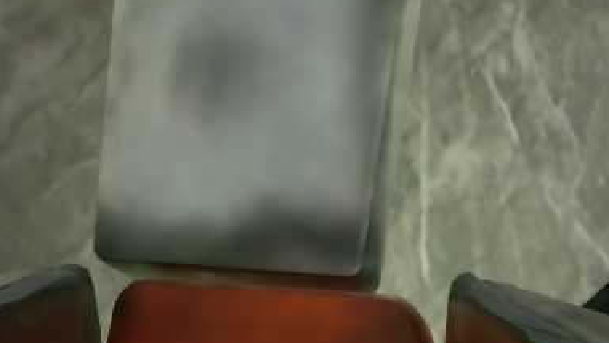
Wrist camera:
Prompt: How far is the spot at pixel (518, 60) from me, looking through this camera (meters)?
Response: ~0.297 m.

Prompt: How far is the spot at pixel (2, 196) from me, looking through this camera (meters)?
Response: ~0.233 m.

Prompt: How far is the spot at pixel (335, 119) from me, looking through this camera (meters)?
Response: ~0.114 m.

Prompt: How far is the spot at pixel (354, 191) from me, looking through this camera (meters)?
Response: ~0.112 m.

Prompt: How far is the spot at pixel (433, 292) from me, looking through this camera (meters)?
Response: ~0.281 m.

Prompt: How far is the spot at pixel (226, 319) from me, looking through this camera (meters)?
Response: ~0.109 m.

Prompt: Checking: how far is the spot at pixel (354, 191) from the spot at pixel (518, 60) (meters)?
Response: ~0.194 m.

